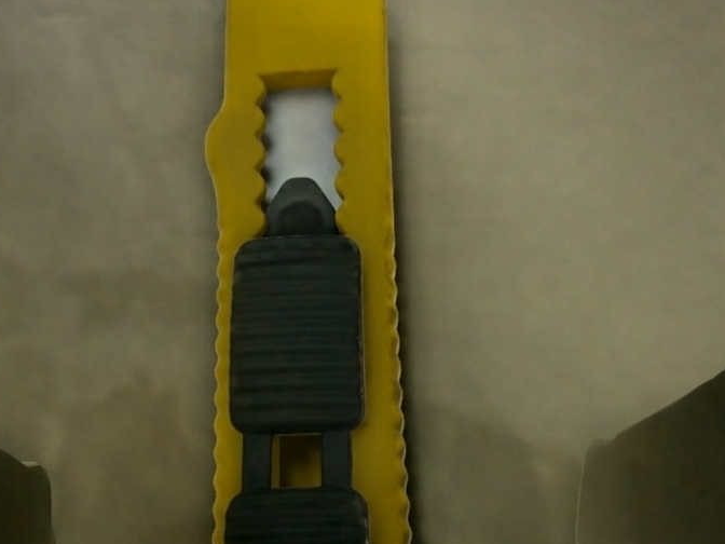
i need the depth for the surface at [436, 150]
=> 0.122 m.
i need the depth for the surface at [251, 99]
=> 0.115 m.
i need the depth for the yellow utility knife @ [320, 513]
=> 0.094 m.
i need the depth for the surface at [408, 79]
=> 0.126 m.
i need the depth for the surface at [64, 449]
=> 0.110 m.
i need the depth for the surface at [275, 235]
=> 0.109 m.
